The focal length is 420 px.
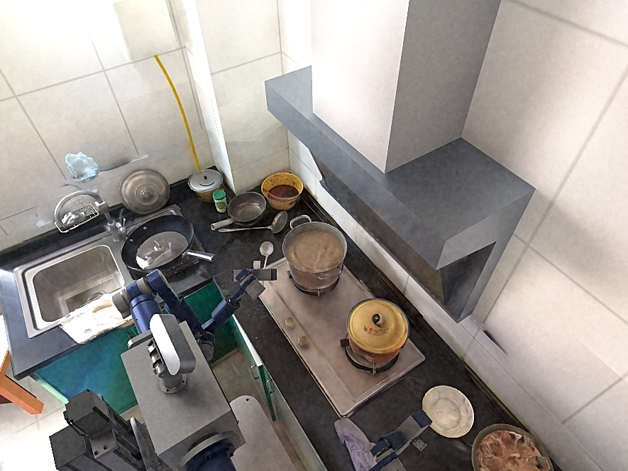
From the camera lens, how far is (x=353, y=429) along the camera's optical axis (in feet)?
4.713

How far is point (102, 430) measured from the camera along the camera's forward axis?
0.944 m

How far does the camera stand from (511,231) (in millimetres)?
1057

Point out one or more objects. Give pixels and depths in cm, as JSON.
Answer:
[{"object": "steel stockpot", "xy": [316, 242], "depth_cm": 176.2}, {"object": "white plate", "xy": [452, 418], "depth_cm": 145.9}, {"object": "yellow container", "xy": [279, 193], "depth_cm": 215.1}, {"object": "black wok", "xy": [130, 261], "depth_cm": 191.6}, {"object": "yellow pot lid", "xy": [381, 329], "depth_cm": 146.9}]

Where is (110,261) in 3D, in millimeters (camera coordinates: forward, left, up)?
(2077, 1003, -126)

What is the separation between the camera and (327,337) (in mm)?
1665

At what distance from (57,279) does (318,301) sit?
49.18 inches

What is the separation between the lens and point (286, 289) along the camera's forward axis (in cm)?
181.3

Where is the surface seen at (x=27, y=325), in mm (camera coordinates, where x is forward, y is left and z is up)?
(1717, 1170, -365)

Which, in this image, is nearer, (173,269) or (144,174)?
(173,269)

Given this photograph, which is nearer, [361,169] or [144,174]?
[361,169]

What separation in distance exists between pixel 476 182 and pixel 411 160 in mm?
158

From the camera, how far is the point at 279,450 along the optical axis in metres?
1.784

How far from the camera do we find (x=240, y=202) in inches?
82.60

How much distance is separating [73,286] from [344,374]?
1.400m

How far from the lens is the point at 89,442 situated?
954mm

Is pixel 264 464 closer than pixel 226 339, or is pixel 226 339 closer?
pixel 264 464

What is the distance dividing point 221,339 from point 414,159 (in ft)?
5.219
